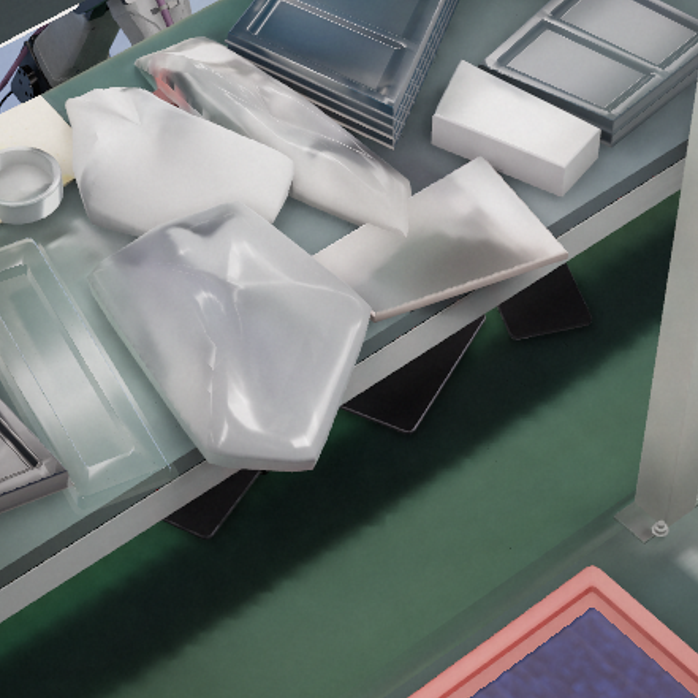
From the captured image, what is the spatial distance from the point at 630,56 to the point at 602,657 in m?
0.528

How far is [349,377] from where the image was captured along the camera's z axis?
1.857 metres

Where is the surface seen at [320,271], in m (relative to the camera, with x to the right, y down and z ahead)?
(-0.021, -0.057, 1.909)

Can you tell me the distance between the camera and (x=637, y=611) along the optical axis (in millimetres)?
2271

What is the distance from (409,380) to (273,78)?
511mm

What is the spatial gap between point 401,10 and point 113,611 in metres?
0.608

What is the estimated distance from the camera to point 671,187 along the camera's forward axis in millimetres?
2079

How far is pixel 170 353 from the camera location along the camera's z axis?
6.054 ft

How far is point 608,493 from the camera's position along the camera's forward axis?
2.405m

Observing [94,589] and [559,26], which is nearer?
[559,26]

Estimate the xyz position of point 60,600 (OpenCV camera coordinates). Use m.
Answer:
(-0.258, 0.225, 2.317)

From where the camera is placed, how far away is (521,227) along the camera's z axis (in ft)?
6.461

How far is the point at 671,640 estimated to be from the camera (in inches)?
88.61

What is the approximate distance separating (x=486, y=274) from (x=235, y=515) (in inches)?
21.08

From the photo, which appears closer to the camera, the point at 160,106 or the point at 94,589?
the point at 160,106

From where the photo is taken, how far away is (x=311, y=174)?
6.521 ft
